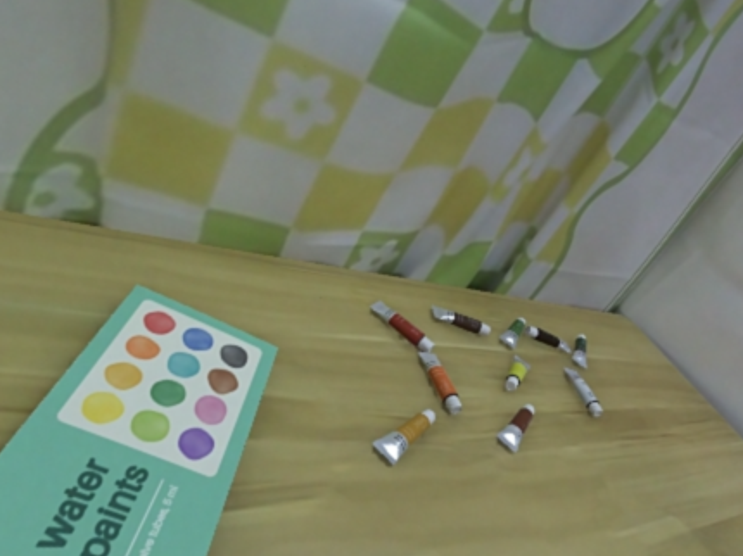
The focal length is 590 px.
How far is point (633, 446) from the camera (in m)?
0.591
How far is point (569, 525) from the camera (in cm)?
44.0
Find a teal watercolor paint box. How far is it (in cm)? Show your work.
Pixel: (47, 527)
Endpoints: (23, 424), (227, 495)
Apparent size = sqrt((227 - 23)**2 + (495 - 424)**2) = 216 px
Real size ~ 9.2 cm
Depth = focal length * real size / apparent size = 590 * 9.2 / 216 = 25.1 cm
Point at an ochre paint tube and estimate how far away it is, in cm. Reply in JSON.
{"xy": [391, 448], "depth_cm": 38.9}
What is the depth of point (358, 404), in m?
0.416
